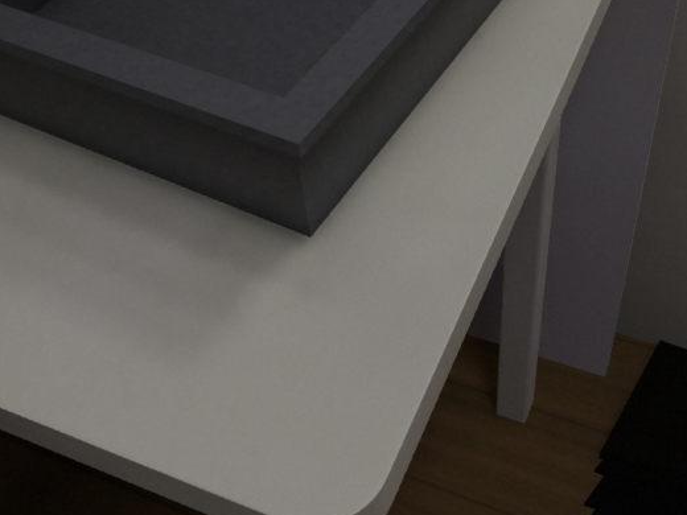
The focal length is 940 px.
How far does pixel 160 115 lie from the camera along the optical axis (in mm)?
448

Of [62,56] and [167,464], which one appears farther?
[62,56]

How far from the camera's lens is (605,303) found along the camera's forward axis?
1.15m

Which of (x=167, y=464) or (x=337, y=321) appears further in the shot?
(x=337, y=321)

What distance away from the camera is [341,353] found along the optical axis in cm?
40.8

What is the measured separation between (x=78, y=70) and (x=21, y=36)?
0.136ft

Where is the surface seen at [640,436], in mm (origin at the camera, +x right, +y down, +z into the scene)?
(371, 223, 1177)

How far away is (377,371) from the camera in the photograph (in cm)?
40.0

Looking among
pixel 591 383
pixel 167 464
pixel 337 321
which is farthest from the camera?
pixel 591 383

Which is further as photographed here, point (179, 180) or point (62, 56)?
point (179, 180)

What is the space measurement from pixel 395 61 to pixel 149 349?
183mm

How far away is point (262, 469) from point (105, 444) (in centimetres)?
6.7

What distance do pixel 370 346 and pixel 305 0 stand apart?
0.26 meters

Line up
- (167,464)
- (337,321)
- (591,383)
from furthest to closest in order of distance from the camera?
1. (591,383)
2. (337,321)
3. (167,464)

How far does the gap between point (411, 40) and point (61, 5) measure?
0.25 m

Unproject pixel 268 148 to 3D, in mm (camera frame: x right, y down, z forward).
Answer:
(-33, -49, 420)

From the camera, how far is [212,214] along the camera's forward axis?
47.0cm

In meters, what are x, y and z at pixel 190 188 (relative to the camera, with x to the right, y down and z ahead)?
(-0.077, -0.035, 0.481)

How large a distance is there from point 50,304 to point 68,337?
23 millimetres

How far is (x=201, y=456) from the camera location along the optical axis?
1.255 feet

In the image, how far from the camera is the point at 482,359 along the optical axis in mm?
1295

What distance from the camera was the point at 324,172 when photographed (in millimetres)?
441

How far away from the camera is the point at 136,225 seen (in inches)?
18.52
